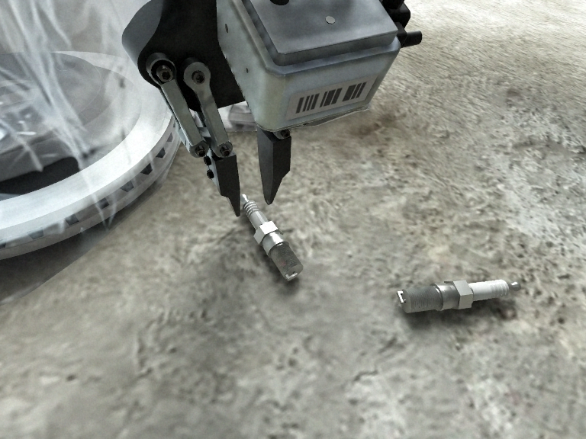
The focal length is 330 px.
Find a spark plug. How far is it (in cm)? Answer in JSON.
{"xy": [272, 245], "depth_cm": 20.7}
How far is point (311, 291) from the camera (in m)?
0.20
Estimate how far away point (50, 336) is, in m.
0.18
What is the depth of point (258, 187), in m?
0.26
